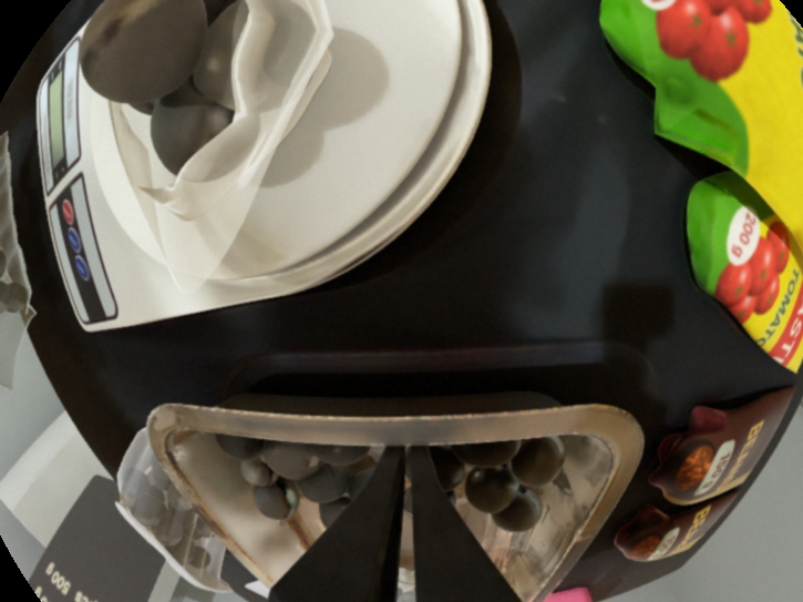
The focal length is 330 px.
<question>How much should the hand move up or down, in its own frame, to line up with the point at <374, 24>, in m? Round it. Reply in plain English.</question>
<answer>The gripper should go 0.13 m up.</answer>
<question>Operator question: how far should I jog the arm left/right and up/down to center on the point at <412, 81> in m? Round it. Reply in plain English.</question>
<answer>Go 0.00 m right and 0.11 m up.</answer>
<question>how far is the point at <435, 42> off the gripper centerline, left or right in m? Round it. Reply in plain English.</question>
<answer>About 0.01 m right.</answer>
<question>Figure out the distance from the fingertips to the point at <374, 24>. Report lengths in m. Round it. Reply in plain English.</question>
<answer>Close to 0.13 m.</answer>
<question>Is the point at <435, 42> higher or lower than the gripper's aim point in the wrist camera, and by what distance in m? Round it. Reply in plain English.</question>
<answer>I'd say 0.13 m up.</answer>
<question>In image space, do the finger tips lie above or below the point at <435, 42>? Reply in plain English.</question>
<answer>The finger tips appear below the point at <435, 42> in the camera image.</answer>
